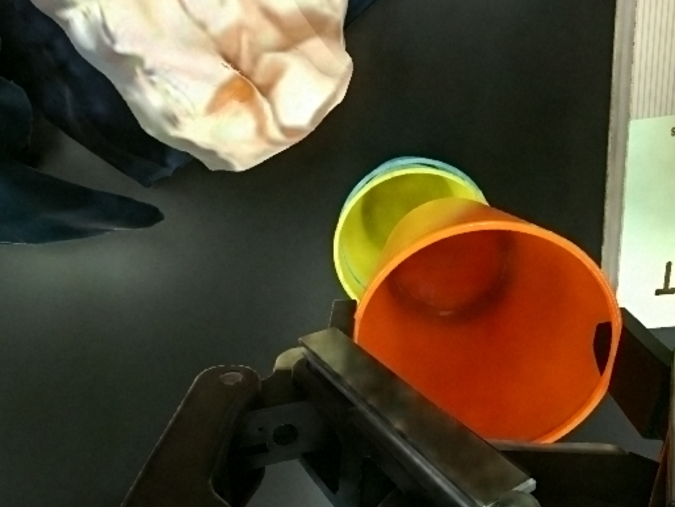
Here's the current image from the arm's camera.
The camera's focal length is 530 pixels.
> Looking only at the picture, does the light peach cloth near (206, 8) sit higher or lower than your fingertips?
Higher
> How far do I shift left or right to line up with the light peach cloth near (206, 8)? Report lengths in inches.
Left: 4.3 in
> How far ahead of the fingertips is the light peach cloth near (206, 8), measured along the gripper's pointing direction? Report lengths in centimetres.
Around 11.0 cm
